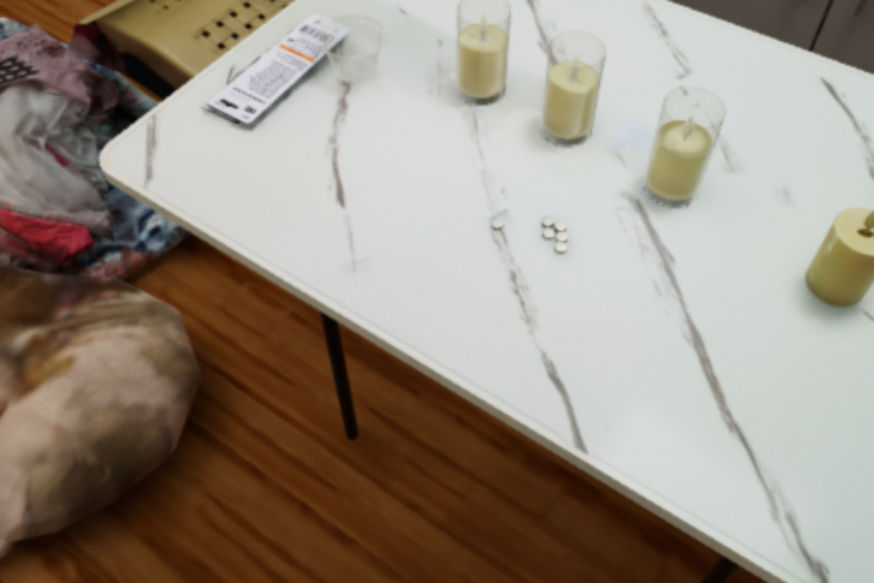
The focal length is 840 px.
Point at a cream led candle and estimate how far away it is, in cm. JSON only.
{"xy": [677, 174], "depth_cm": 73.6}
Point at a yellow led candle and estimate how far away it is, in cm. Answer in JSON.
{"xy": [838, 279], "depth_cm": 67.3}
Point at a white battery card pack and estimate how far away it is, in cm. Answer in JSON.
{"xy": [279, 74], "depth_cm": 87.3}
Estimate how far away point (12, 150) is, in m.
1.50
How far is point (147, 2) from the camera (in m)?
1.52
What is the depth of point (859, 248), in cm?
64.5
